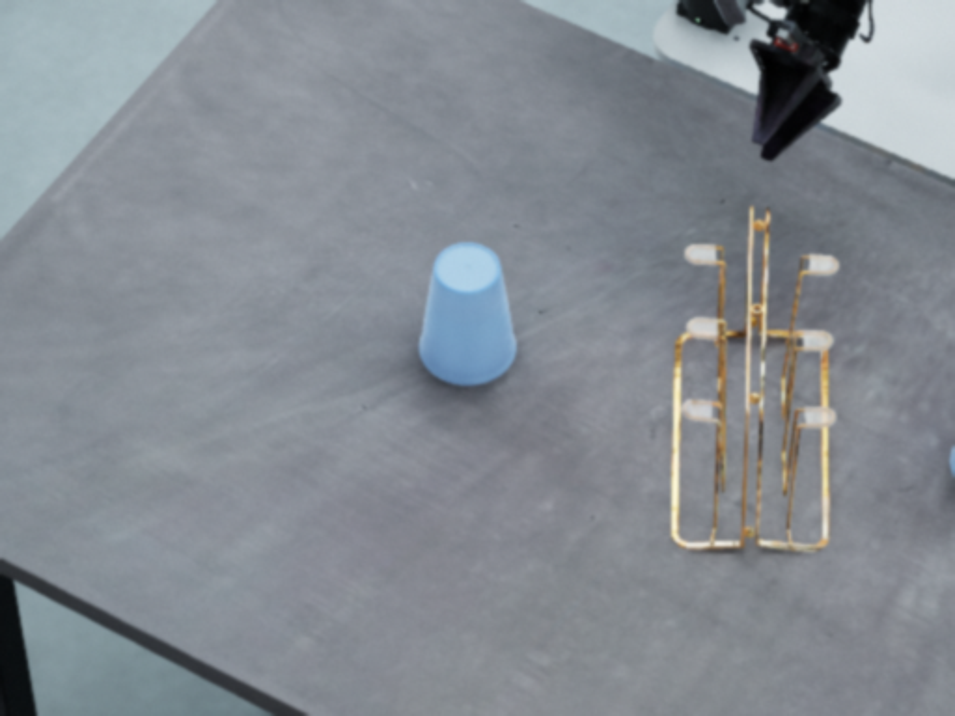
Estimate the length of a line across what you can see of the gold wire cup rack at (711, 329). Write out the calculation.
Actual size ≈ 26.0 cm
Edge pixels: (751, 536), (758, 220)
Size in the image = √((758 − 751)² + (536 − 220)²) = 316 px
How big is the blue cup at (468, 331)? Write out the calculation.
Actual size ≈ 12.7 cm
Edge pixels: (468, 242), (468, 385)
Size in the image = 385 − 242 = 143 px
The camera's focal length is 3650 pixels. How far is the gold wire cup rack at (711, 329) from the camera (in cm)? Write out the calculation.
Depth = focal length × actual size ÷ size in the image = 3650 × 26.0 ÷ 316 = 300.3 cm
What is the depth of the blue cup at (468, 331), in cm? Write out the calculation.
Depth = focal length × actual size ÷ size in the image = 3650 × 12.7 ÷ 143 = 324.2 cm
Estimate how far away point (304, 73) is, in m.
3.346
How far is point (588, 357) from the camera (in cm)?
313.6
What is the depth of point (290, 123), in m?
3.307
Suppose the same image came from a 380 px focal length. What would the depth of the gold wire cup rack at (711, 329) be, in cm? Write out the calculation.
Depth = focal length × actual size ÷ size in the image = 380 × 26.0 ÷ 316 = 31.3 cm
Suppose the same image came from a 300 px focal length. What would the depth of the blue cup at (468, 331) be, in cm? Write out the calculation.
Depth = focal length × actual size ÷ size in the image = 300 × 12.7 ÷ 143 = 26.6 cm
